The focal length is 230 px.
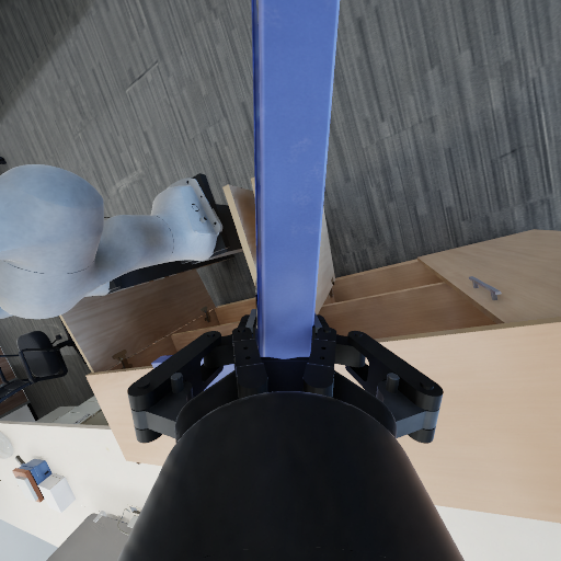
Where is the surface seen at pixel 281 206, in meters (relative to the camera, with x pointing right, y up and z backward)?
(0.000, 0.041, -0.127)

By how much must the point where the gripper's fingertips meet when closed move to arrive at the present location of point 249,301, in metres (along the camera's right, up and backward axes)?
(-0.213, -0.110, -1.350)

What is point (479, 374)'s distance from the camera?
1.385ft

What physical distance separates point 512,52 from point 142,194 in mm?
2146

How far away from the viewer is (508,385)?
41.0 centimetres

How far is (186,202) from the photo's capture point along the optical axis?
1.855 feet

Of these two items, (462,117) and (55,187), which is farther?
(462,117)

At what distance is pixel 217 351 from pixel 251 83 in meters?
1.610

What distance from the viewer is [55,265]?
0.318m

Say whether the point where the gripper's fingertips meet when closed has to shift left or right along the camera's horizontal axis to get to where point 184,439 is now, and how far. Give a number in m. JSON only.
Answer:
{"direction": "left", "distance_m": 0.026}

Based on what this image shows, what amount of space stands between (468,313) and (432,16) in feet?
4.069

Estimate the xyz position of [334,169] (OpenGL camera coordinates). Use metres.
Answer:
(0.293, 0.601, -1.227)

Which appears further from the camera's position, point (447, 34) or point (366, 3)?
point (366, 3)

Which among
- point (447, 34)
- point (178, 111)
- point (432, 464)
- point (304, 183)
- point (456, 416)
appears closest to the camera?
point (304, 183)

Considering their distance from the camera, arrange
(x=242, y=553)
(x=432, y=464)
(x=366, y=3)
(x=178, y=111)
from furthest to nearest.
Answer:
(x=178, y=111) → (x=366, y=3) → (x=432, y=464) → (x=242, y=553)

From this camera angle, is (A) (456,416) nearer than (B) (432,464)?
Yes

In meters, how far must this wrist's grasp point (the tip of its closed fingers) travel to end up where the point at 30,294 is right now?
0.392

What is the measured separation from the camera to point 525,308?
0.438 meters

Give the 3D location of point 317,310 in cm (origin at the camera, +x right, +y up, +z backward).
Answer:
(13.5, -11.1, -83.6)

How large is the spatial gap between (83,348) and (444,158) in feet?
5.873

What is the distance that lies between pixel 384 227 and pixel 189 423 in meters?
1.318

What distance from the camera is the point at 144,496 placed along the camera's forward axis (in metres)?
1.315

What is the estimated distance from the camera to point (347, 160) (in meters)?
1.195

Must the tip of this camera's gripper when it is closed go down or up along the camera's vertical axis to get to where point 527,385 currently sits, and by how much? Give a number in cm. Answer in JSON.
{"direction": "down", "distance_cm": 15.0}

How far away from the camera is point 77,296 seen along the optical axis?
0.382 metres

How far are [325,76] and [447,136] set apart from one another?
1.311m

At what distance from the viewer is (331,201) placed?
1.272 metres
